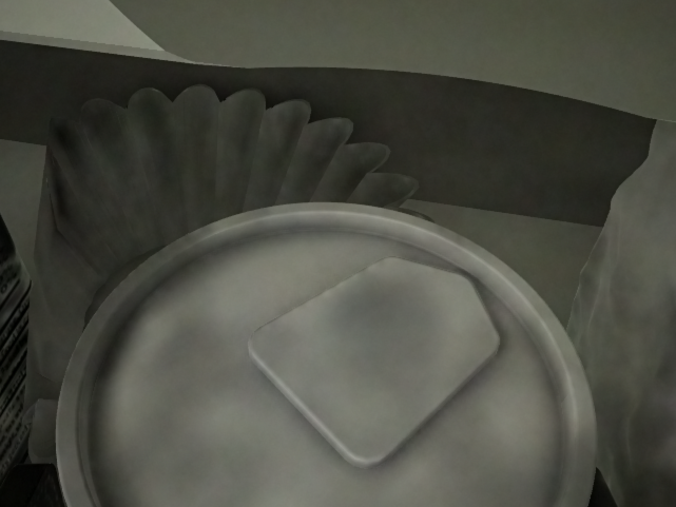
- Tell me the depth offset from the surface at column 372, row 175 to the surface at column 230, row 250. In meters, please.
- Roughly -0.193 m
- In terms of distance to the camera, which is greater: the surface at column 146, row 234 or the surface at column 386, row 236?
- The surface at column 146, row 234
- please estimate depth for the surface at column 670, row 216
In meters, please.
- Roughly 0.147 m
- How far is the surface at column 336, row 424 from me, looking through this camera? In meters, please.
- Roughly 0.097 m
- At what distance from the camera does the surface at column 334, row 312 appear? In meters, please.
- Roughly 0.111 m
